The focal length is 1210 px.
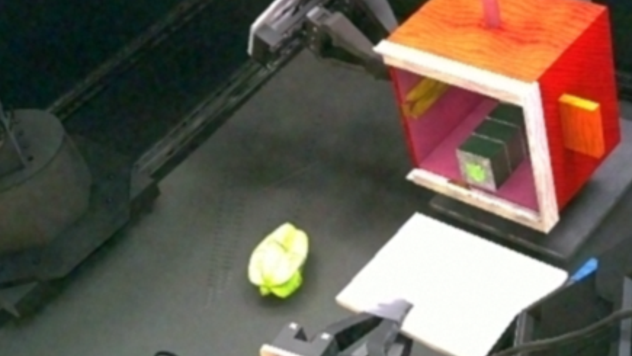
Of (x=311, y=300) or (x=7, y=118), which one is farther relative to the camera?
(x=7, y=118)

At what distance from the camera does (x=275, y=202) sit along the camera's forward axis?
3.867ft

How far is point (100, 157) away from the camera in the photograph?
4.048 feet

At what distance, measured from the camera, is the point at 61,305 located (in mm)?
1142

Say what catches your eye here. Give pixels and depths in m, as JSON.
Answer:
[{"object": "red box", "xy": [583, 148], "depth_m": 0.944}, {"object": "dark green block", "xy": [503, 130], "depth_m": 1.014}, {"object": "green star fruit", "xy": [281, 263], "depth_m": 1.062}]

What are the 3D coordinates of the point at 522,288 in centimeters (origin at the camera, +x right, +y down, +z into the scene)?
(14.2, 7.6, 82.8)

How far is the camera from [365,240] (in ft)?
3.646

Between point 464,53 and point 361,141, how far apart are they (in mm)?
290

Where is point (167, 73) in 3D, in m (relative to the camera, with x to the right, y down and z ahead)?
(-0.169, -0.119, 1.389)

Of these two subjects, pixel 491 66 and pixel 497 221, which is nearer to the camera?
pixel 491 66

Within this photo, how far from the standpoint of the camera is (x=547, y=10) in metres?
0.957

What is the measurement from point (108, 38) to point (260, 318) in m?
0.482

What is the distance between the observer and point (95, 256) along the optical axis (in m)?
1.180

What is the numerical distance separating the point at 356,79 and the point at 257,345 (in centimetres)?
36.2

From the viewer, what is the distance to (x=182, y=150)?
127.1cm

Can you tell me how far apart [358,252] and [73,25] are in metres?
0.468

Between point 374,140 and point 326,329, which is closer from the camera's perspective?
point 326,329

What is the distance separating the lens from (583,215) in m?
1.055
